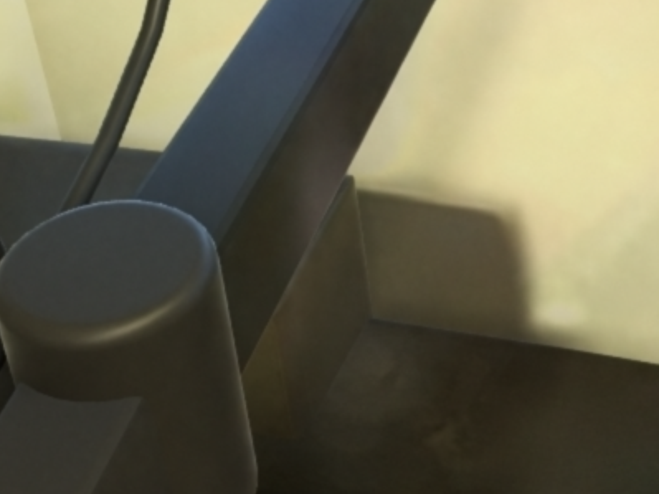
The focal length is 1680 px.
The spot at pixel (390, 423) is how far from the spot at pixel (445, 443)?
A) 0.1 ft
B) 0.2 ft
B) 0.2 ft
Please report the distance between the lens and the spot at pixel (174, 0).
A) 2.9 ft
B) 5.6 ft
B) 5.6 ft
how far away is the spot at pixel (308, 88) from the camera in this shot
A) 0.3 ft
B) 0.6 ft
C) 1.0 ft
C) 1.0 ft
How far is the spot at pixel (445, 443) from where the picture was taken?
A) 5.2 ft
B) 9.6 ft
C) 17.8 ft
A) 5.2 ft
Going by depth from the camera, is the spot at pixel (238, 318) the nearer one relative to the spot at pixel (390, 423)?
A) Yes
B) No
A) Yes
